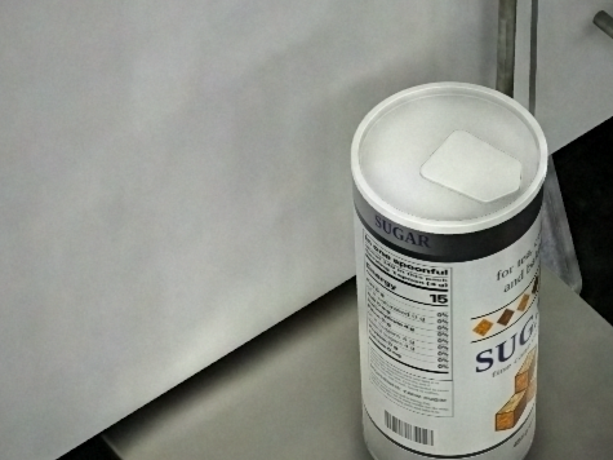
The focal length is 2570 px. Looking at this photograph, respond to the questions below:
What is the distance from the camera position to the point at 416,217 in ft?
3.247

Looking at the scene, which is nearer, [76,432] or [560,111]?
[76,432]

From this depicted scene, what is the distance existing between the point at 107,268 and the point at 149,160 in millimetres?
55

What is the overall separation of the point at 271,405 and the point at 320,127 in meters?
0.134

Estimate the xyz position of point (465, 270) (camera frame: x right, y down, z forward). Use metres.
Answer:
(0.062, 0.016, 1.009)

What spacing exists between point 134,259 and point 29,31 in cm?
15.5

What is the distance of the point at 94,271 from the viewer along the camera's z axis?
1070 mm

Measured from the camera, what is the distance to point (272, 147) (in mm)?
1096

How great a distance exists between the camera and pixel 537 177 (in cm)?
100.1

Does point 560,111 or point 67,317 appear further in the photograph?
point 560,111

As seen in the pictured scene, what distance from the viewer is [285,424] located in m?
1.150

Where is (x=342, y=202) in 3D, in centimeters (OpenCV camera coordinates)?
(1.6, -1.2, 115.3)

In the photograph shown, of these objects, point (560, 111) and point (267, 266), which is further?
point (560, 111)

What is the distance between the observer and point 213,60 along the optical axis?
3.394 feet

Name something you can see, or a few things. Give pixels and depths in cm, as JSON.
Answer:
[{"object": "white container", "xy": [421, 163], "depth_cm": 101.4}]

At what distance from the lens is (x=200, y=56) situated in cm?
102.8

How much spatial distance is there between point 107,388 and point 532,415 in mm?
186

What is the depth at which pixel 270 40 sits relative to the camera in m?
1.050
